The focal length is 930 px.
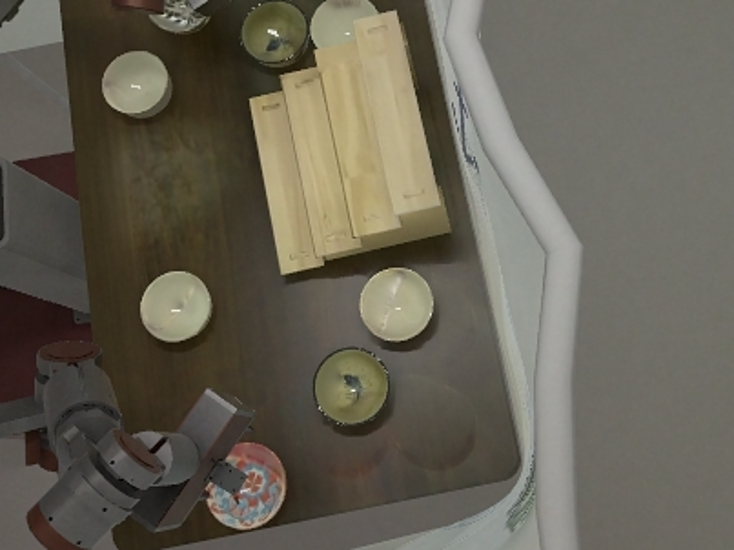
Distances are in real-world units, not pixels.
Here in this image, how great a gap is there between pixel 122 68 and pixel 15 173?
24.6 cm

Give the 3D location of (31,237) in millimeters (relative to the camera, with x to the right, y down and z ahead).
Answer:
(-513, -59, 1475)

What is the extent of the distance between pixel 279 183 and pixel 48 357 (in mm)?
456

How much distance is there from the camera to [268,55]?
5.046ft

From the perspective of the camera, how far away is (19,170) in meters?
1.46

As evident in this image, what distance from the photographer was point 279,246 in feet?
4.70

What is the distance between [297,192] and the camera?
4.744ft

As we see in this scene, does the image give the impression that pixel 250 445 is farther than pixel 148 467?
Yes

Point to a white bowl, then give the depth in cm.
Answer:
[146,82], 156.4 cm

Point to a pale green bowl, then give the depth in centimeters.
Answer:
(183, 317), 148.2 centimeters

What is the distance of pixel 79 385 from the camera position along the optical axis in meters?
1.02

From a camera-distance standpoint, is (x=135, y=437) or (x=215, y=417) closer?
(x=135, y=437)

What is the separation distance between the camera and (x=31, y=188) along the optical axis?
149.7 cm

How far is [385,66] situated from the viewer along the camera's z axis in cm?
126.8

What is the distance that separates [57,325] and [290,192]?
77.4 cm

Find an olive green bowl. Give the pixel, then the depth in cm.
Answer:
(259,33), 154.4 cm

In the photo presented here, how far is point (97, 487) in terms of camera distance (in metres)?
0.86

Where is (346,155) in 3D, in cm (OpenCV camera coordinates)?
(-2.9, -17.0, 131.9)

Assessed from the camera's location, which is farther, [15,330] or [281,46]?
[15,330]

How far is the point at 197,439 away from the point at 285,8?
792mm
